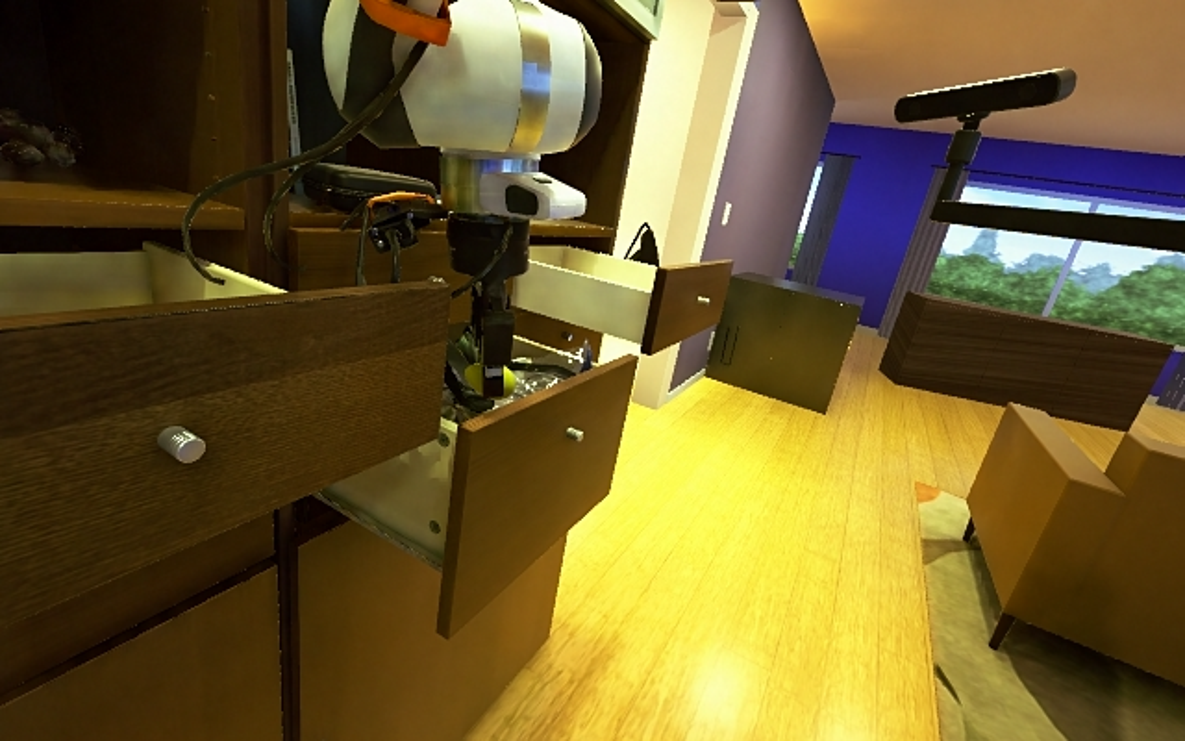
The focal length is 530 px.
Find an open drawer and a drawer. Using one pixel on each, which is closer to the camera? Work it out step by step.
Open drawer: pixel (508, 480), depth ~ 51.0 cm
Drawer: pixel (697, 304), depth ~ 85.1 cm
Comparison: 51.0 < 85.1
Closer: open drawer
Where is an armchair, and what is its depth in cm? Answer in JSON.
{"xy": [1104, 547], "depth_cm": 149.1}
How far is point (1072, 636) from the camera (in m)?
1.568
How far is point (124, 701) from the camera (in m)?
0.467
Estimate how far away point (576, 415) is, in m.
0.605
